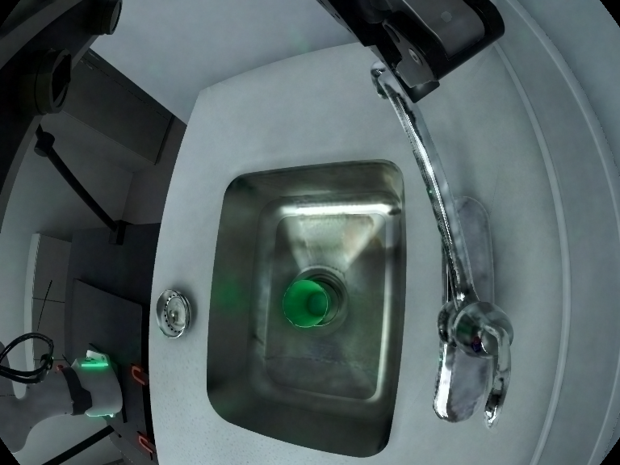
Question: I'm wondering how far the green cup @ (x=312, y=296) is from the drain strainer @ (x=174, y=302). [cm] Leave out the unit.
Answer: 25.3

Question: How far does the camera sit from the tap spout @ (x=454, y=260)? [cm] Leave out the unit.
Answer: 17.9

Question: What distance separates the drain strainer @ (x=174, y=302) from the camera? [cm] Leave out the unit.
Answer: 36.0

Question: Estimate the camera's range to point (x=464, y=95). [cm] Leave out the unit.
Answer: 28.2

